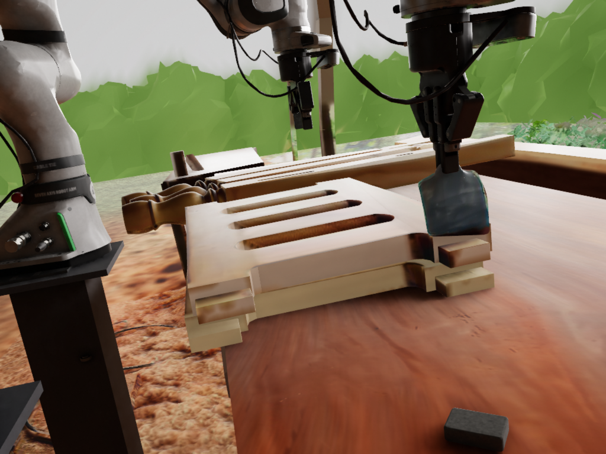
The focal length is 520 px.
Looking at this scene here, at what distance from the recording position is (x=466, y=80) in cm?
59.2

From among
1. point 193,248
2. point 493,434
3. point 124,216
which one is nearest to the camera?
point 493,434

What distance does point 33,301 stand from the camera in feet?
3.153

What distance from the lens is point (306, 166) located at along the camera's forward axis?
152.1 centimetres

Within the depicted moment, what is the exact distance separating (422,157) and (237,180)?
51.0cm

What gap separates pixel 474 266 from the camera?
67.8 centimetres

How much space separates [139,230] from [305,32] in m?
0.600

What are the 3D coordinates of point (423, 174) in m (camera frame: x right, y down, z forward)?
(0.334, -0.145, 1.437)

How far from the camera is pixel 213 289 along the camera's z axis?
0.612 meters

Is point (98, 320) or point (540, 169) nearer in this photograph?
point (98, 320)

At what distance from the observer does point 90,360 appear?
3.296ft

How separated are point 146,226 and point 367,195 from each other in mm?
564

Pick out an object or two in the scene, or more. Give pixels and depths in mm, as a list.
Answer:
- grey sanding sponge [491, 427]: 376 mm
- light wooden slatted panel [288, 295]: 666 mm
- blue-grey sandpaper sheet [468, 209]: 663 mm

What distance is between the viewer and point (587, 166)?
1.235 metres

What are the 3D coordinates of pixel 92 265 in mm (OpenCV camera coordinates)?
(-394, 72, 968)

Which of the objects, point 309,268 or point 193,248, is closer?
point 309,268

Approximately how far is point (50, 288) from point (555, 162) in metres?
1.221

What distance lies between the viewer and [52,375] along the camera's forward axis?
0.995 metres
